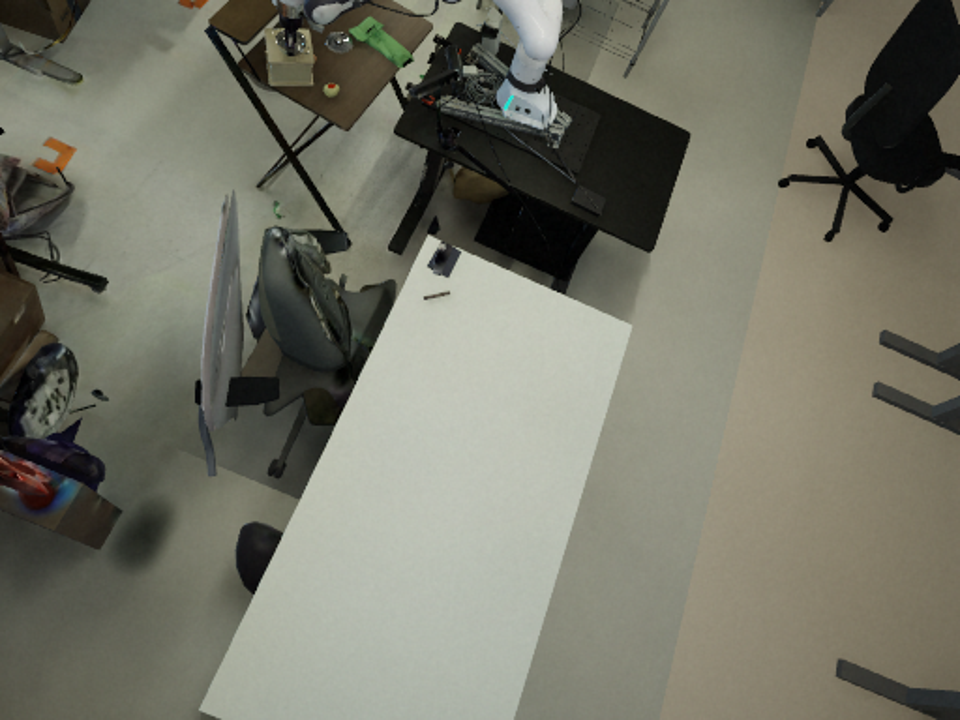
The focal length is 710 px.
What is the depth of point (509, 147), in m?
2.535
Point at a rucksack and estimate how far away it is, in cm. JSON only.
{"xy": [300, 284], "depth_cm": 204.5}
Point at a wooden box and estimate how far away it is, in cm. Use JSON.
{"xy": [291, 74], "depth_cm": 243.5}
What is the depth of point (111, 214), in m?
2.927
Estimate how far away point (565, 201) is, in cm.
249.9
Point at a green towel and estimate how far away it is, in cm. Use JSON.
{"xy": [392, 47], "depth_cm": 263.4}
